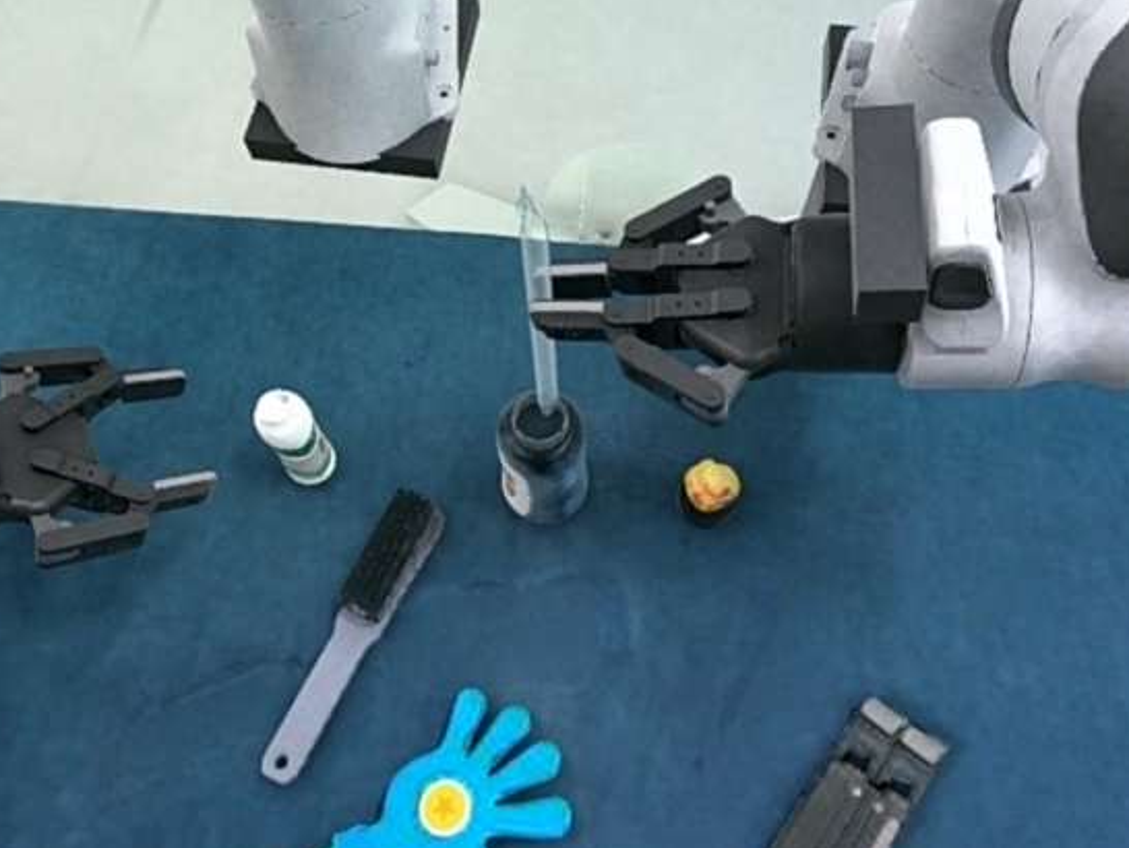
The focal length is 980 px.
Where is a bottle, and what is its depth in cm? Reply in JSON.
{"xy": [530, 439], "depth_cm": 61.5}
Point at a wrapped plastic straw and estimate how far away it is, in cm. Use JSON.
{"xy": [538, 230], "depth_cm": 43.3}
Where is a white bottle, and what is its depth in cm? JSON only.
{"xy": [309, 464], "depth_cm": 70.0}
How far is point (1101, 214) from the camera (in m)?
0.377
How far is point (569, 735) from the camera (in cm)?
65.6
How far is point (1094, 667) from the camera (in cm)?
67.0
